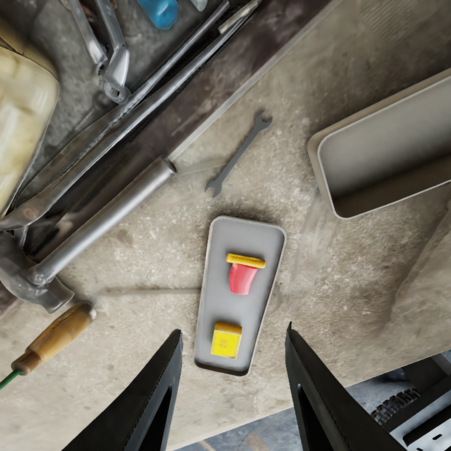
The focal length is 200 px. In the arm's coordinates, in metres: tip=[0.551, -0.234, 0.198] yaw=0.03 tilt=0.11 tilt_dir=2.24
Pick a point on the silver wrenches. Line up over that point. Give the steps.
Silver wrenches: at (116, 62)
Going straight down, the gripper lands at: (242, 234)
Error right in the image ~ -0.115 m
Error up in the image ~ 0.163 m
Image right, in the arm's axes = (cos(yaw), sin(yaw)) = (cos(0.03), sin(0.03)) = (1.000, 0.030)
Image up, in the arm's axes = (-sin(yaw), cos(yaw)) = (-0.030, 1.000)
Move = error right * image right + error up * image up = -0.115 * (1.000, 0.030) + 0.163 * (-0.030, 1.000) = (-0.120, 0.160) m
Target = tip + move = (0.551, -0.234) + (-0.120, 0.160) = (0.431, -0.074) m
Distance to move = sqrt((-0.120)**2 + 0.160**2) = 0.200 m
Lined up to begin with (within 0.02 m)? 0.200 >= 0.02, so no
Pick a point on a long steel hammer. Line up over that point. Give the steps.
Long steel hammer: at (26, 272)
Going straight down, the gripper lands at: (242, 234)
Error right in the image ~ -0.273 m
Error up in the image ~ -0.056 m
Image right, in the arm's axes = (cos(yaw), sin(yaw)) = (cos(0.03), sin(0.03)) = (1.000, 0.030)
Image up, in the arm's axes = (-sin(yaw), cos(yaw)) = (-0.030, 1.000)
Move = error right * image right + error up * image up = -0.273 * (1.000, 0.030) + (-0.056) * (-0.030, 1.000) = (-0.271, -0.064) m
Target = tip + move = (0.551, -0.234) + (-0.271, -0.064) = (0.280, -0.298) m
Distance to move = sqrt((-0.271)**2 + (-0.064)**2) = 0.278 m
Lined up to begin with (within 0.02 m)? 0.278 >= 0.02, so no
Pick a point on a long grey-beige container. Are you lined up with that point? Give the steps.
Long grey-beige container: at (356, 169)
Going straight down, the gripper lands at: (242, 234)
Error right in the image ~ 0.109 m
Error up in the image ~ 0.072 m
Image right, in the arm's axes = (cos(yaw), sin(yaw)) = (cos(0.03), sin(0.03)) = (1.000, 0.030)
Image up, in the arm's axes = (-sin(yaw), cos(yaw)) = (-0.030, 1.000)
Move = error right * image right + error up * image up = 0.109 * (1.000, 0.030) + 0.072 * (-0.030, 1.000) = (0.107, 0.075) m
Target = tip + move = (0.551, -0.234) + (0.107, 0.075) = (0.658, -0.159) m
Distance to move = sqrt(0.107**2 + 0.075**2) = 0.131 m
Lined up (within 0.02 m)? 0.131 >= 0.02, so no
